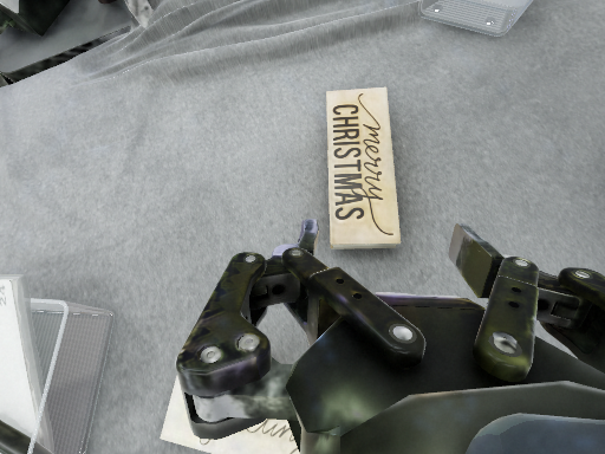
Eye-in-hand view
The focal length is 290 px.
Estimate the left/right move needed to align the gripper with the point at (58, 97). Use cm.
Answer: left: 32.2cm
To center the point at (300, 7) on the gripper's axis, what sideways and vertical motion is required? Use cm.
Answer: left: 6.5cm, up: 15.6cm
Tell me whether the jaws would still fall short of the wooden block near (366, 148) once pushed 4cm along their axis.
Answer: yes
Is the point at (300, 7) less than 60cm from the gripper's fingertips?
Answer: yes
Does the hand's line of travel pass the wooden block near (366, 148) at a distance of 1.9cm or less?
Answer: no
